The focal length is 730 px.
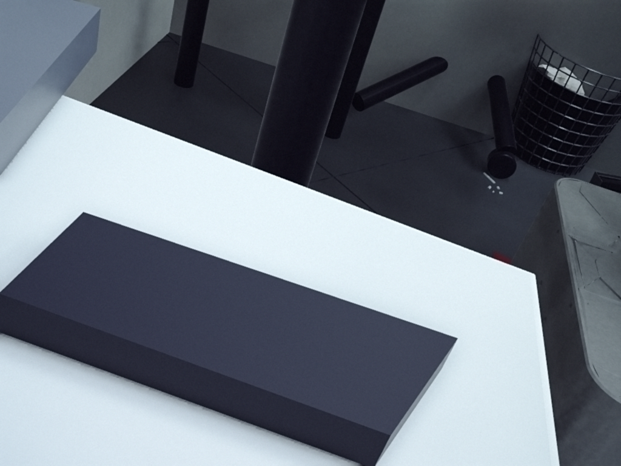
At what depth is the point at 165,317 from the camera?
6.06 inches

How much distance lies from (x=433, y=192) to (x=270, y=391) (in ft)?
4.613

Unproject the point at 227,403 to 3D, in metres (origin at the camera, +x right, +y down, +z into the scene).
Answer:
(-0.017, 0.035, 0.150)

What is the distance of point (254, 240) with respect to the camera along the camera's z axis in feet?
0.665

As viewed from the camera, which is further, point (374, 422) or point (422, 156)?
point (422, 156)

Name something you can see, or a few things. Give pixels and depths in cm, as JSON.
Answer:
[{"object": "waste basket", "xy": [577, 121], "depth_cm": 164.1}, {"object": "black rectangular slab", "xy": [354, 406], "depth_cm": 14.8}]

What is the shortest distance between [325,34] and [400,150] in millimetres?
1205

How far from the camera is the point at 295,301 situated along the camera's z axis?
169mm

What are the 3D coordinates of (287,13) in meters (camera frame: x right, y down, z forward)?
(-0.054, -0.521, 1.737)

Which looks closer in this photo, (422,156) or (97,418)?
(97,418)

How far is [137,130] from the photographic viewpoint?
0.232 metres

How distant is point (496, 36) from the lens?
1691mm

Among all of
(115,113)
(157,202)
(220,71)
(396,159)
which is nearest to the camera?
(157,202)

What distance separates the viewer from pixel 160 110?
149.4 centimetres

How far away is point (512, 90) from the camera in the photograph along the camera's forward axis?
1.755 metres

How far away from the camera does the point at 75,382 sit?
14.9cm

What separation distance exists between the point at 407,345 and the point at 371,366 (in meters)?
0.013

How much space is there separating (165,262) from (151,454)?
0.147 ft
